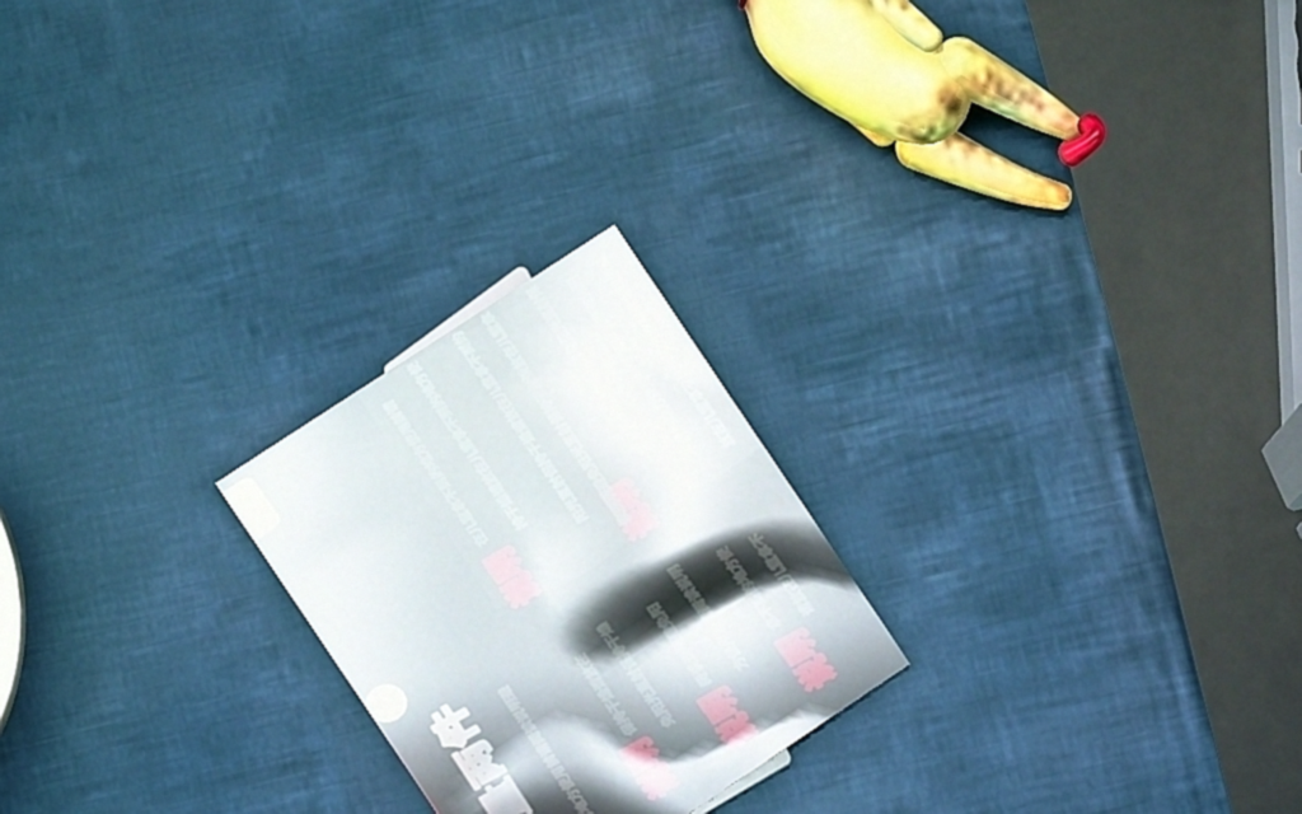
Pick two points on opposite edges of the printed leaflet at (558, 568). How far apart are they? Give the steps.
True size ≈ 14.0 cm
Opposite edges: (410, 347), (719, 806)
Size in the image = √((719 − 410)² + (806 − 347)²) = 553 px
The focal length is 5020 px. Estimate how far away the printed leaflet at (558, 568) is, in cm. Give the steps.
Distance = focal length × true size / size in the image = 5020 × 14.0 / 553 = 127.1 cm
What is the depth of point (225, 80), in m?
1.281
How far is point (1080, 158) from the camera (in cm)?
126.2
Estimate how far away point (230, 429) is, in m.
1.265
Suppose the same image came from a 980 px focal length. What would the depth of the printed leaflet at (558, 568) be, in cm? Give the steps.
Distance = focal length × true size / size in the image = 980 × 14.0 / 553 = 24.8 cm
